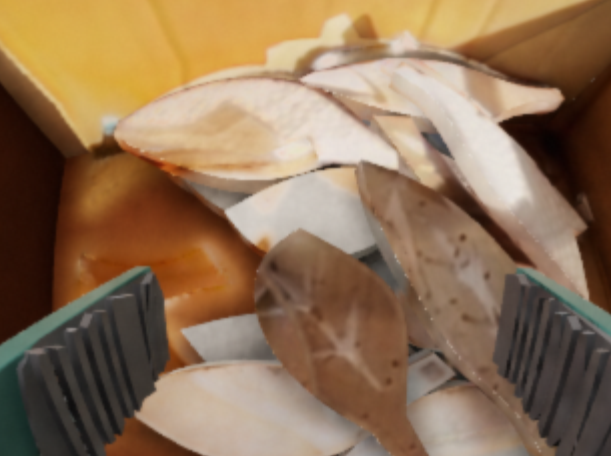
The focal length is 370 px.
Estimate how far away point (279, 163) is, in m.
0.124
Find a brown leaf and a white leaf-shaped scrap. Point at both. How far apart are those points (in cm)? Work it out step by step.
Brown leaf: at (333, 339), depth ≈ 10.4 cm
White leaf-shaped scrap: at (479, 139), depth ≈ 12.5 cm
Offset in the image plane ≈ 8.5 cm
Depth offset = 12.5 - 10.4 = 2.1 cm
Straight-line distance = sqrt(offset in the image plane^2 + depth offset^2) = sqrt(8.5^2 + 2.1^2) = 8.8 cm
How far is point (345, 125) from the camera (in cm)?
13.2
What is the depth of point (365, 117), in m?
0.143
